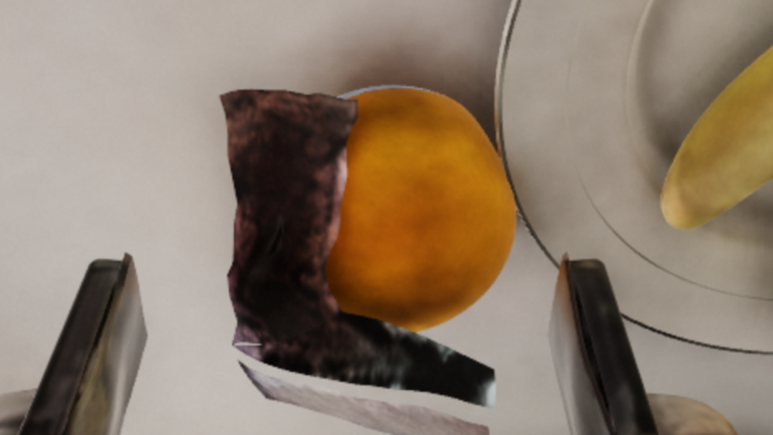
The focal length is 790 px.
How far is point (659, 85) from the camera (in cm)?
16.8
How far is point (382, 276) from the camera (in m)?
0.146
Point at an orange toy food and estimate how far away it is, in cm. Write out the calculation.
Pixel: (412, 213)
Edge pixels: (365, 88), (374, 386)
Size in the image = sqrt((374 - 365)^2 + (386 - 88)^2) = 298 px
Physical size: about 5.5 cm
Distance from the camera = focal length * physical size / size in the image = 790 * 5.5 / 298 = 14.6 cm
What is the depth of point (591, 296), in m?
0.127
